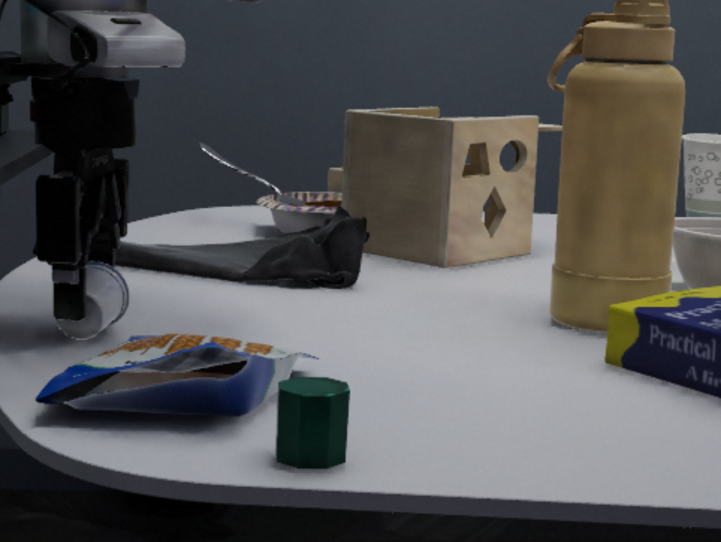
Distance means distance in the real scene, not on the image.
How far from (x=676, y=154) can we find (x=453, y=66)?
172.1 centimetres

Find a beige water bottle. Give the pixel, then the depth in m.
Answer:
[612, 243], 1.089 m

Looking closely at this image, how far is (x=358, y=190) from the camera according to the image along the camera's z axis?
142.9 centimetres

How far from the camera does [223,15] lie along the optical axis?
108.01 inches

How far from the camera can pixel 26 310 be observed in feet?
3.609

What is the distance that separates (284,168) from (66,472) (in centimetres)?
207.9

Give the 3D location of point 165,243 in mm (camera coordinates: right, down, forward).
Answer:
(-199, -28, 1447)

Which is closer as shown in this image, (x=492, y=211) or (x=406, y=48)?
(x=492, y=211)

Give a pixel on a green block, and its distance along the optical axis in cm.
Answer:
[325, 427], 74.0 cm

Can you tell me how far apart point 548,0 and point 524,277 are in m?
1.551

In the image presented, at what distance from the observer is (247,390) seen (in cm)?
82.6

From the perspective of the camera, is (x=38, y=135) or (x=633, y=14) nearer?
(x=38, y=135)

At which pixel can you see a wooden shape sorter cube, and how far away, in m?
(425,168), 1.367 m

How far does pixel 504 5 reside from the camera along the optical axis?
2773 mm

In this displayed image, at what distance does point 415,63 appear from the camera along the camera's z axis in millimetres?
2783

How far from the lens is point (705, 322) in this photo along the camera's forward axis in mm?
950

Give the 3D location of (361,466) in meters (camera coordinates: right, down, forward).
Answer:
(0.000, 0.103, 0.753)

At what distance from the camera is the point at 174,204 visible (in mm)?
2805

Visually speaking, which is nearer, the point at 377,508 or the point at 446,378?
the point at 377,508

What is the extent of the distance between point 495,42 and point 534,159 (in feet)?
4.542

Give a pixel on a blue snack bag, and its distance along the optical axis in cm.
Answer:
(184, 396), 82.1 cm
